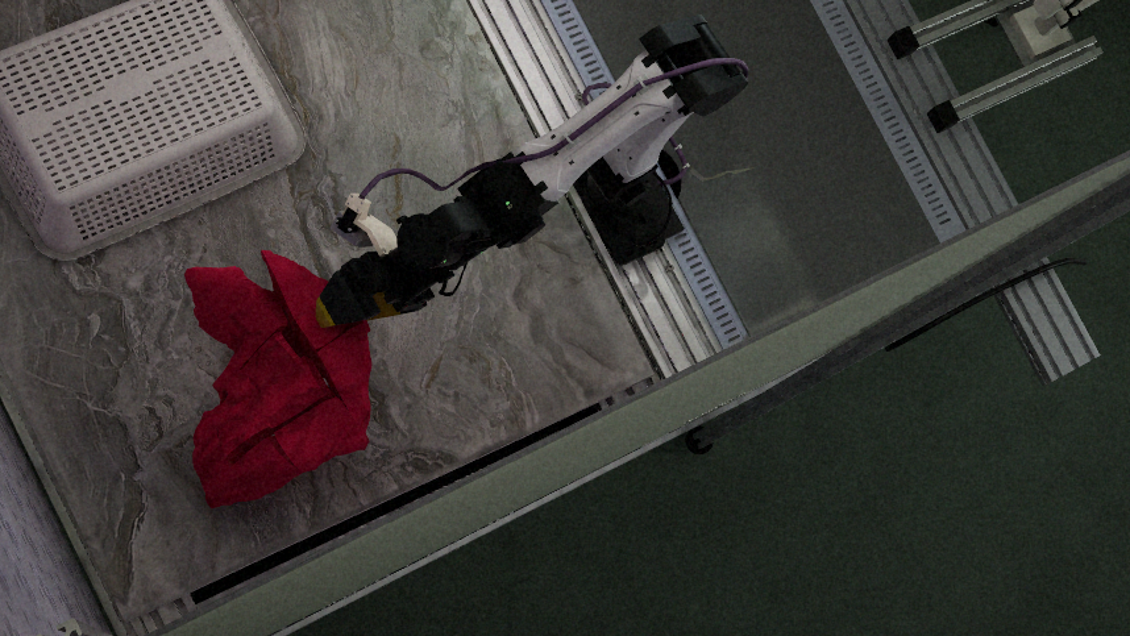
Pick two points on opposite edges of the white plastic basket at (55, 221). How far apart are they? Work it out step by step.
Physical size: about 25.1 cm
Edges: (90, 16), (176, 216)
Size in the image = sqrt((176 - 90)^2 + (216 - 16)^2) = 218 px
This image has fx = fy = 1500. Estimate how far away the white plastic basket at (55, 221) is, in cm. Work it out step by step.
Depth = focal length * physical size / size in the image = 1500 * 25.1 / 218 = 172.7 cm
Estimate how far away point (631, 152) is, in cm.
176.3
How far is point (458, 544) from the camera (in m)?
2.421
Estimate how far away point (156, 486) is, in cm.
176.0
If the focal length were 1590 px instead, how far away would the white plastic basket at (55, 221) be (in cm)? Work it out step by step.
Depth = focal length * physical size / size in the image = 1590 * 25.1 / 218 = 183.1 cm
